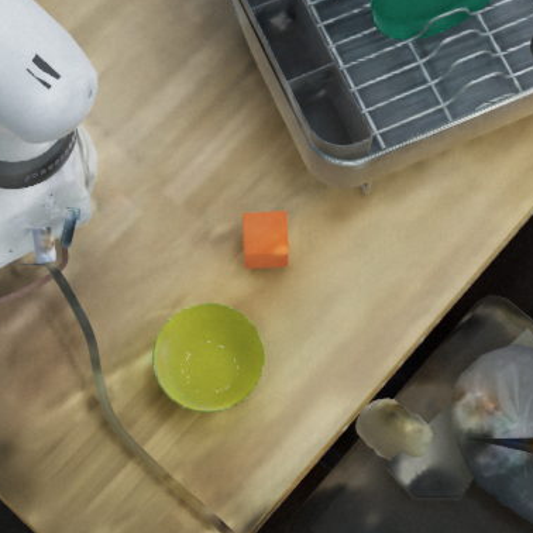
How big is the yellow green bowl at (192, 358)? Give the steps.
True span: about 12.1 cm
Edge pixels: (152, 358), (264, 358)
Apparent span = 264 - 152 = 112 px
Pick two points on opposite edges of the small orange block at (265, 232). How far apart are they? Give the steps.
True span: about 6.6 cm
Edge pixels: (264, 211), (267, 267)
Apparent span = sqrt((267 - 264)^2 + (267 - 211)^2) = 56 px
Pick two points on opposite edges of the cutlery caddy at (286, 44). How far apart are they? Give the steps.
True span: about 6.4 cm
Edge pixels: (267, 54), (319, 28)
Apparent span = sqrt((319 - 267)^2 + (54 - 28)^2) = 58 px
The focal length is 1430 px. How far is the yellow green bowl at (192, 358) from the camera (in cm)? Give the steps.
Distance from the camera = focal length * true span / apparent span = 1430 * 12.1 / 112 = 154.5 cm
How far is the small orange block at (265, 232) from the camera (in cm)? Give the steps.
Distance from the camera = focal length * true span / apparent span = 1430 * 6.6 / 56 = 168.5 cm
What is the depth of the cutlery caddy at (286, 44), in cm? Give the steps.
Distance from the camera = focal length * true span / apparent span = 1430 * 6.4 / 58 = 157.8 cm
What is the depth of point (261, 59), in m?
1.61
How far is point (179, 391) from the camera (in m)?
1.56
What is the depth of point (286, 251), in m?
1.58
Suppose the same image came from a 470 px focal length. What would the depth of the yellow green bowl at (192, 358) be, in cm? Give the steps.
Distance from the camera = focal length * true span / apparent span = 470 * 12.1 / 112 = 50.8 cm
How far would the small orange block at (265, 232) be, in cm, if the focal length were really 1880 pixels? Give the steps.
Distance from the camera = focal length * true span / apparent span = 1880 * 6.6 / 56 = 221.6 cm
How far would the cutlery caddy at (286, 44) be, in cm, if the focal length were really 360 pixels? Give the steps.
Distance from the camera = focal length * true span / apparent span = 360 * 6.4 / 58 = 39.7 cm
